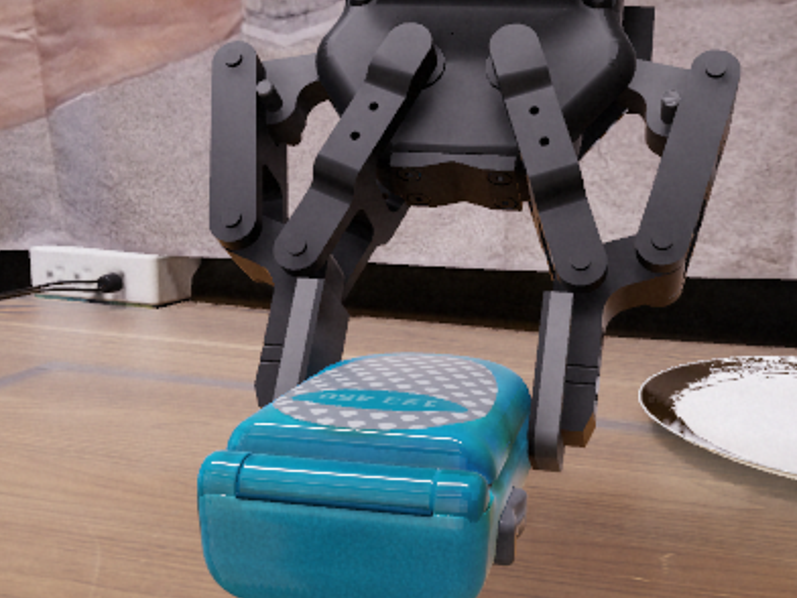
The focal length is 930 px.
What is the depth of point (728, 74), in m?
0.222
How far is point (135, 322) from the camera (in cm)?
78.7
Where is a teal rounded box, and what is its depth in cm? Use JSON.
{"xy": [375, 479], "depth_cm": 15.4}
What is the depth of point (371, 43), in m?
0.240
